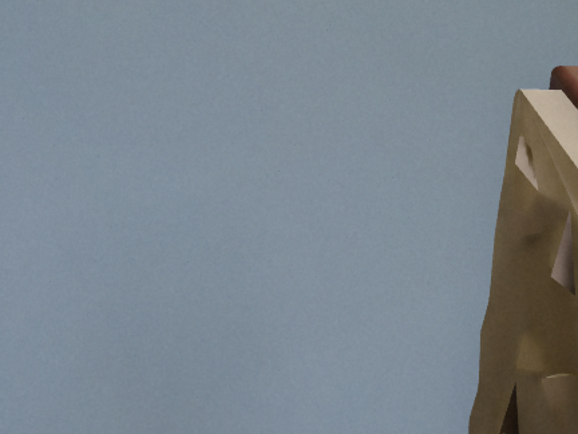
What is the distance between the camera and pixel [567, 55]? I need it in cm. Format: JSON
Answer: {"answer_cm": 15.8}
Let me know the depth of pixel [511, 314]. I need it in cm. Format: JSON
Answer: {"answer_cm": 6.5}
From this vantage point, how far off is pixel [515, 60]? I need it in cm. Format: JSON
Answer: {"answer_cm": 15.6}
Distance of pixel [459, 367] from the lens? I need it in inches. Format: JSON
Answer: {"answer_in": 5.3}
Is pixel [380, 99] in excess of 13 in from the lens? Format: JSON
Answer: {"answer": false}
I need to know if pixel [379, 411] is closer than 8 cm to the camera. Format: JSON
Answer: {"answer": false}
